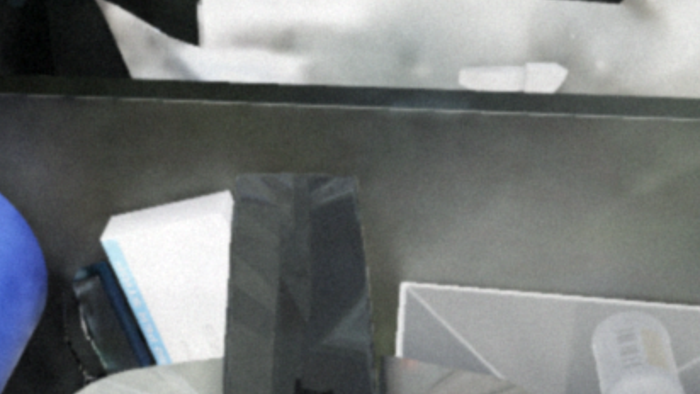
**Question:** Please report the distance between the lens and the spot at (62,87). I need it in millimeters.
**Answer:** 451mm

**Question:** which of the spot at (437,194) and the spot at (677,50) does the camera see from farther away
**Answer:** the spot at (677,50)

**Question:** Is the spot at (393,89) less than 800mm away from where the picture was taken?
**Answer:** yes

**Question:** How far back from the lens is the binder clip located at (126,354) (millimeters)?
**Answer:** 494mm

**Question:** What's the distance to the spot at (293,165) from the camera position (millimeters)?
**Answer:** 453mm

**Question:** Under 310mm from the camera, the spot at (459,138)?
**Answer:** no

**Question:** Along the viewing direction, how far away is the spot at (79,158) (millimeters)?
**Answer:** 459mm

